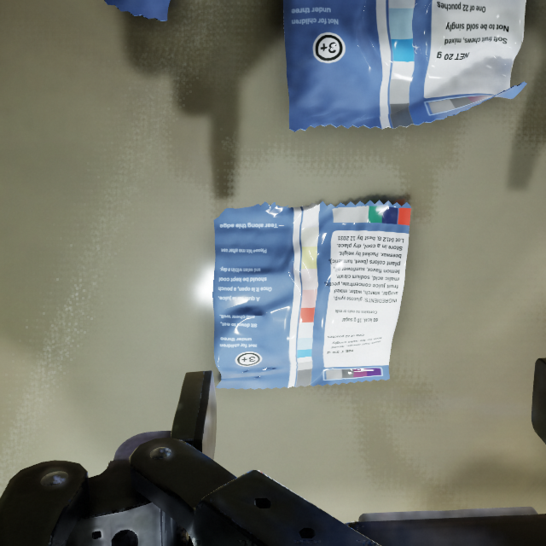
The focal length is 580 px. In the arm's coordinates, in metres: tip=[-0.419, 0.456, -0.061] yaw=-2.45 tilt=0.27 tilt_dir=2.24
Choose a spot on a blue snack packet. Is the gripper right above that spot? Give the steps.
Blue snack packet: pixel (339, 295)
Spot straight below the gripper: (346, 305)
Gap right in the picture ≈ -0.002 m
Gap up in the picture ≈ 0.003 m
Picture right, in the arm's axes = (cos(yaw), sin(yaw)) = (cos(-2.45), sin(-2.45)) = (-0.770, -0.638)
Picture up, in the arm's axes = (-sin(yaw), cos(yaw)) = (0.638, -0.770)
Move = gap right × picture right + gap up × picture up = -0.002 × (-0.770, -0.638) + 0.003 × (0.638, -0.770) = (0.003, -0.001) m
Goal = tip + move = (-0.419, 0.456) + (0.003, -0.001) = (-0.416, 0.455) m
Distance to move = √(0.003² + (-0.001)²) = 0.003 m
Lined up (within 0.02 m)? 0.003 < 0.02, so yes
